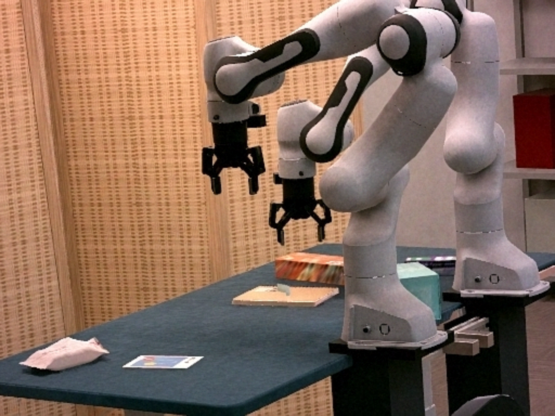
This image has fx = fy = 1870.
### Depth of the spot at 165,195 from the viewer?
5.32 m

### Is the spot at 372,286 nearer to the camera than the notebook near 308,293, or the other way round?
the spot at 372,286

### The spot at 513,328 — depth?
4.30 m

